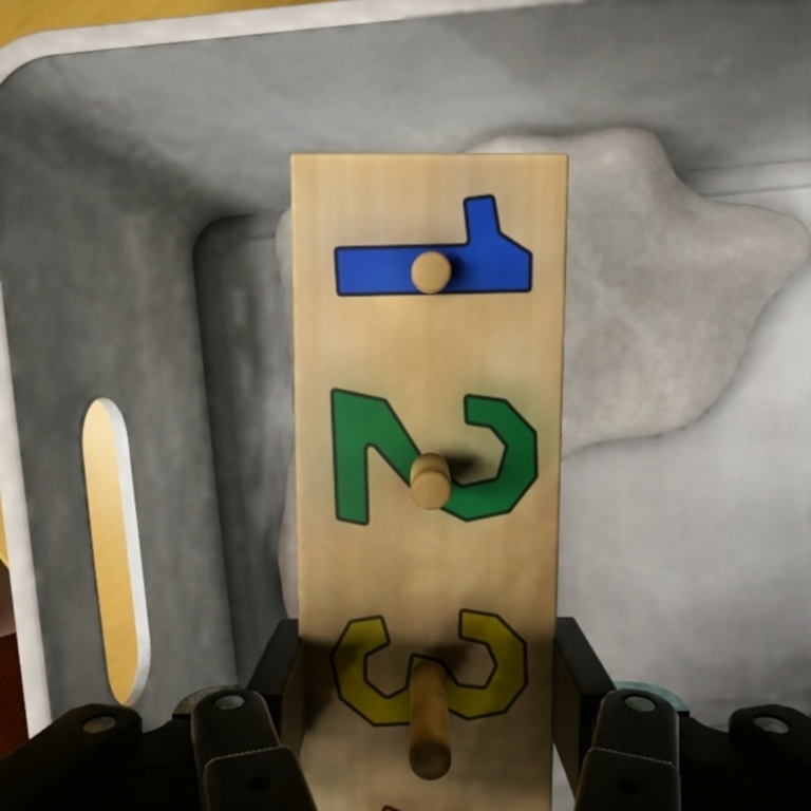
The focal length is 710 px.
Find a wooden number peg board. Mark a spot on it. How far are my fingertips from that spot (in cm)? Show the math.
Where the fingertips would meet: at (424, 656), depth: about 16.4 cm
Wooden number peg board: at (426, 315), depth: about 14.0 cm
Ahead = object depth - fingertip depth = 14.0 - 16.4 = -2.4 cm
Right of the fingertips: about 0.0 cm
Down from the fingertips: about -7.5 cm
Distance = sqrt(ahead^2 + right^2 + down^2) = sqrt((-2.4)^2 + 0.0^2 + (-7.5)^2) = 7.9 cm
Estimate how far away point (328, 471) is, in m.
0.143
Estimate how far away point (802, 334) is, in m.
0.341
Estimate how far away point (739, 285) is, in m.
0.305
